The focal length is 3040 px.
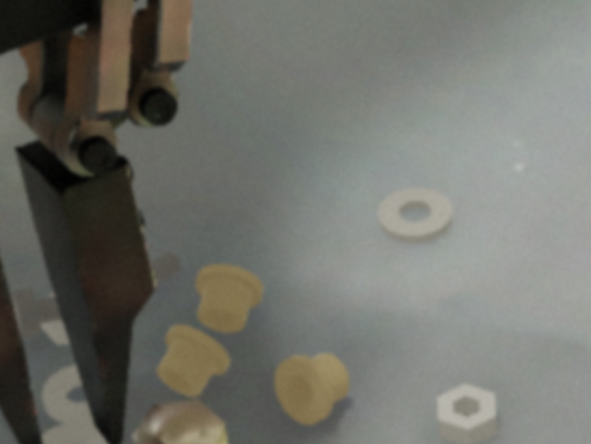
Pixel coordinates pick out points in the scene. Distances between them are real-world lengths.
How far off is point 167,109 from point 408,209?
138 millimetres

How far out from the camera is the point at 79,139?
518mm

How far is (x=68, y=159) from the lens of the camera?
1.701ft

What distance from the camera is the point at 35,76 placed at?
53.2 cm

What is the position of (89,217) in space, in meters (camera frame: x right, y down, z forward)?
(-0.036, -0.001, 0.527)

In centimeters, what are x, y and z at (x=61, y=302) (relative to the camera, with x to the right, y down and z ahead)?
(-4.2, 1.4, 55.0)

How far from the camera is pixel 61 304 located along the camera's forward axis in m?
0.55

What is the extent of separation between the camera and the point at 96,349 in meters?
0.54

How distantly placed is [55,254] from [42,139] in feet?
0.08

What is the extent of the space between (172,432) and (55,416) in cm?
2.8

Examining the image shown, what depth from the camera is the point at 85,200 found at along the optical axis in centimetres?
52.5

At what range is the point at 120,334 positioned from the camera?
54.1cm

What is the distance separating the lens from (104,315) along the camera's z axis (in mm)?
536
